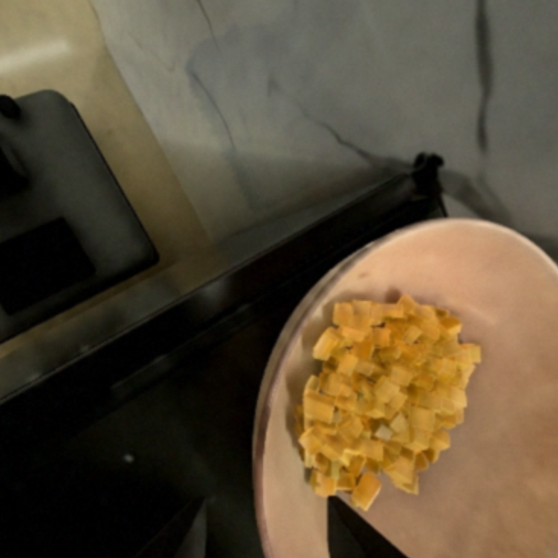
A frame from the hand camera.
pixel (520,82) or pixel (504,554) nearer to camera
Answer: Pixel (520,82).
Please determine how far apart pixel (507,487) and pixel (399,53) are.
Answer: 238 millimeters.
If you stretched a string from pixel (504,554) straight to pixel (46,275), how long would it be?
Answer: 811 millimeters.
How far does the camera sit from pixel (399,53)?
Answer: 164 millimeters.
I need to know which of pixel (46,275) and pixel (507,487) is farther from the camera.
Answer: Pixel (46,275).
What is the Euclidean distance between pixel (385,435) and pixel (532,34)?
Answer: 175 millimeters.
